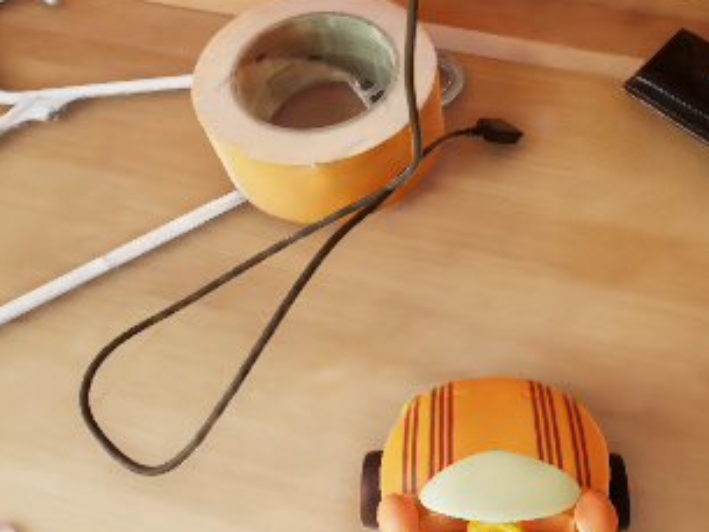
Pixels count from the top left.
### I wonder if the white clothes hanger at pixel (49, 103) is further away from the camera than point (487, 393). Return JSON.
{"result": true}

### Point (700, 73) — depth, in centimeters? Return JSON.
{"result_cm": 33}

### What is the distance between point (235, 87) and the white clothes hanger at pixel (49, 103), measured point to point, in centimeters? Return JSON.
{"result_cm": 14}

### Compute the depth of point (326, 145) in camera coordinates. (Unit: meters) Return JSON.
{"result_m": 0.31}

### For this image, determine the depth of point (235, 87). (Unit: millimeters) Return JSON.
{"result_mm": 339}

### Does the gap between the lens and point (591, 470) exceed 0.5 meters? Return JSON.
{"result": false}

